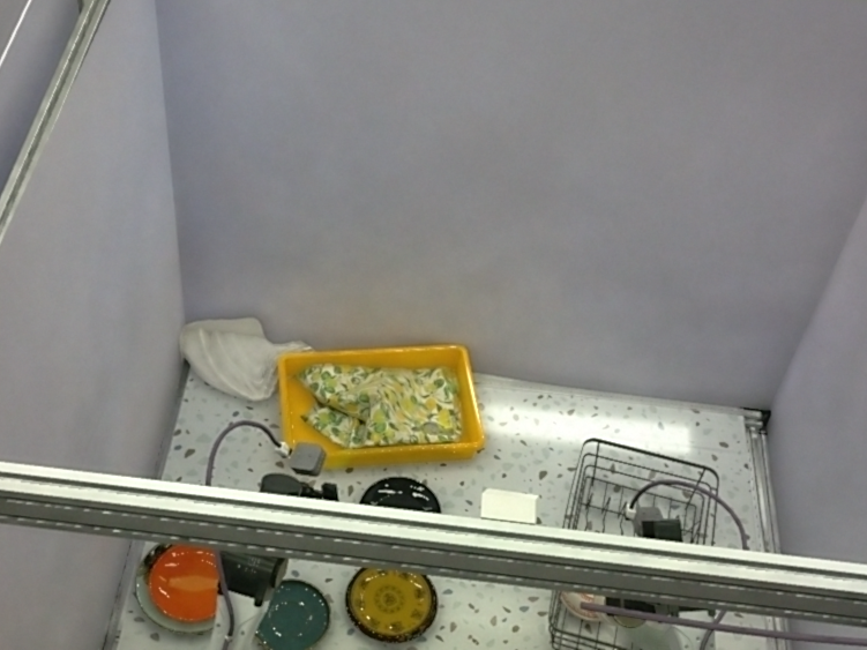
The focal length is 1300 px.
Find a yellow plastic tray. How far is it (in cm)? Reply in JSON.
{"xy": [471, 432], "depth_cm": 248.5}
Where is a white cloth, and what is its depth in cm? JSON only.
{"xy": [244, 364], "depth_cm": 255.6}
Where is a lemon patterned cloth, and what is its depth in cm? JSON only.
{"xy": [361, 413], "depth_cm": 246.9}
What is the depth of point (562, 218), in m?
2.28
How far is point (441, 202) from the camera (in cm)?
228.7
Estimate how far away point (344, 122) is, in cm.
217.6
